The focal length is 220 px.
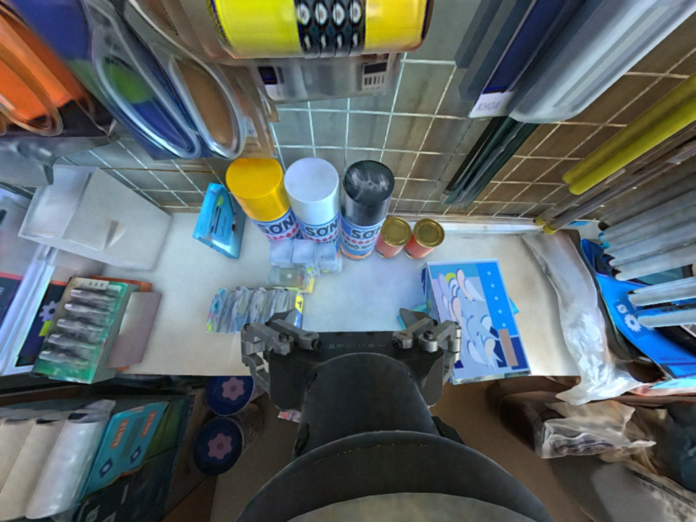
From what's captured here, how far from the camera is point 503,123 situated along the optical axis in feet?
0.780

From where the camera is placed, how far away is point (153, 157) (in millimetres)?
231

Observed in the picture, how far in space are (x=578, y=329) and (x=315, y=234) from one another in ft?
1.548

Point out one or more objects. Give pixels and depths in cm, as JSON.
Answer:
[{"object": "clear plastic sheet", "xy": [592, 338], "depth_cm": 36.1}, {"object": "small orange tin", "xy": [425, 237], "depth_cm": 38.3}]

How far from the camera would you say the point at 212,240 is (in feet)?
1.121

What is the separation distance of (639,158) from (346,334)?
0.420 meters

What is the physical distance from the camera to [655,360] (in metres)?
0.332

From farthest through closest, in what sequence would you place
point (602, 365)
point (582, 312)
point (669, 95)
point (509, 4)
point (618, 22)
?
1. point (582, 312)
2. point (602, 365)
3. point (669, 95)
4. point (509, 4)
5. point (618, 22)

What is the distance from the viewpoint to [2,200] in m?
0.284

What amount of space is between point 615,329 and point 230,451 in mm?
781

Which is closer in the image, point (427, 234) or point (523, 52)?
point (523, 52)

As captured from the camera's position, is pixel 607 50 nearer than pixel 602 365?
Yes

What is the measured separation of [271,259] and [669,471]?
918 mm

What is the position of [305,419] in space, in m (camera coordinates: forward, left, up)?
(0.070, 0.013, -0.050)

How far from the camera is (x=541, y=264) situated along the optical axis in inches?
16.80

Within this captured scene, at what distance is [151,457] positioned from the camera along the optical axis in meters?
0.387

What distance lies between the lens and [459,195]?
1.100ft

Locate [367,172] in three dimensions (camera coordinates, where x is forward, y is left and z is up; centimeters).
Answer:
(26.0, -2.3, 10.5)
